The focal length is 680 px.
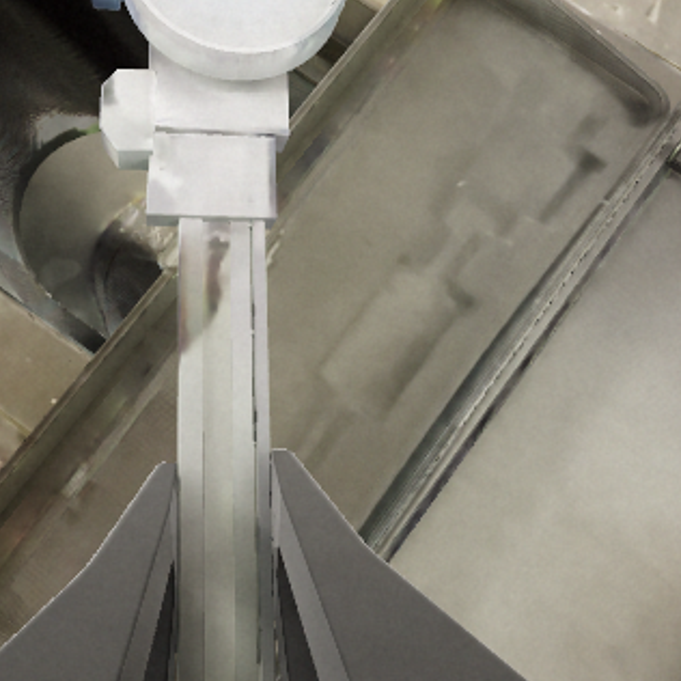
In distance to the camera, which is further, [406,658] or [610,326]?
[610,326]

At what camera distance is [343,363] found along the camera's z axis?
247 millimetres

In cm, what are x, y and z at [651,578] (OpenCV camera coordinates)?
(10.4, 8.1, 25.6)

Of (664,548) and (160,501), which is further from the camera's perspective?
(664,548)

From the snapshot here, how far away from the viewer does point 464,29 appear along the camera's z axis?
0.881ft

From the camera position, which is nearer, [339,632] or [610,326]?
[339,632]

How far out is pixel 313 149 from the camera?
0.832 ft

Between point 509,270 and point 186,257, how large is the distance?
17.3cm

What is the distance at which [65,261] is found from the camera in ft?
2.290

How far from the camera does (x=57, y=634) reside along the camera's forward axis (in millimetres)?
62

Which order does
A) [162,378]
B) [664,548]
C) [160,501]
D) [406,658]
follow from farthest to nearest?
[664,548], [162,378], [160,501], [406,658]

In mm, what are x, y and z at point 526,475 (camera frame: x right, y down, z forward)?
(63, 46, 253)

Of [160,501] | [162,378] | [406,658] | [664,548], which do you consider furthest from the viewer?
[664,548]

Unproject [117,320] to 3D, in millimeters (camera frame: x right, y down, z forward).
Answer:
(-239, -22, 701)

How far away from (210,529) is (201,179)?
57 millimetres

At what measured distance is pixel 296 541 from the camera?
0.080m

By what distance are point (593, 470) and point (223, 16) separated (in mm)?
207

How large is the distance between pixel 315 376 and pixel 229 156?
138 millimetres

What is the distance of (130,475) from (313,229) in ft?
0.358

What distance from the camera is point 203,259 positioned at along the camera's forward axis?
4.46 inches

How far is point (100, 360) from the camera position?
21.0 cm

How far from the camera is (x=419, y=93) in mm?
263
